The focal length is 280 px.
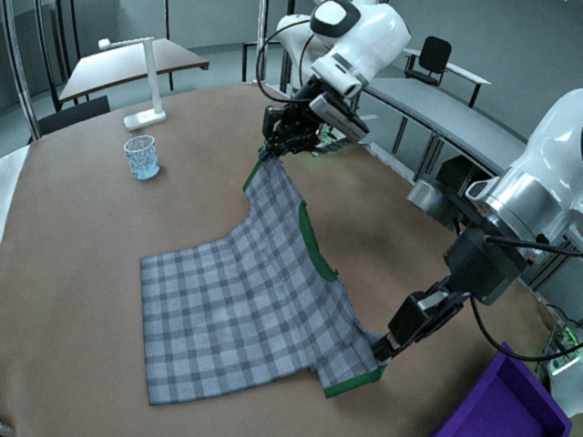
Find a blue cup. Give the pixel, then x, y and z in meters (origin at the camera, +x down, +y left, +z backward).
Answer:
[145, 173], at (-0.130, 0.422, -0.717)

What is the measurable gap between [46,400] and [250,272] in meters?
0.477

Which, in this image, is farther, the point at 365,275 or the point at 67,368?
the point at 365,275

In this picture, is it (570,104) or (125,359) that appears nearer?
(570,104)

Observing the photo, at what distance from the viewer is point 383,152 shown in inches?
86.77

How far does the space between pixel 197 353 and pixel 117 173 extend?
60.2 centimetres

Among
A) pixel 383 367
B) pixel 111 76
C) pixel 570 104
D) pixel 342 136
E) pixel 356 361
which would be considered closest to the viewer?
pixel 570 104

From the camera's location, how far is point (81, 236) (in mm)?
537

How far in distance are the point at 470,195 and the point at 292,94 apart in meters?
0.654

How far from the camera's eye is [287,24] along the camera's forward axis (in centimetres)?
63.8

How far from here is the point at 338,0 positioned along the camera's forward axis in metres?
0.366

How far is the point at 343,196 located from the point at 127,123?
860 millimetres

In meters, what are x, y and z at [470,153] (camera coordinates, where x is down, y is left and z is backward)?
(-0.320, -0.880, -1.141)

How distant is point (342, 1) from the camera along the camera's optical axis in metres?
0.365

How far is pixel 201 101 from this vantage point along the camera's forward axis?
1.118 metres

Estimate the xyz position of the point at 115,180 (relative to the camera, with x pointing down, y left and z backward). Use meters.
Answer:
(-0.110, 0.513, -0.690)

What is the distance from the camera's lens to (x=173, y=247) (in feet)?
1.815

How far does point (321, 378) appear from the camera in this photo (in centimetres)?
34.9

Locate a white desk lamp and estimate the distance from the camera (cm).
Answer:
(153, 115), 96.0 cm
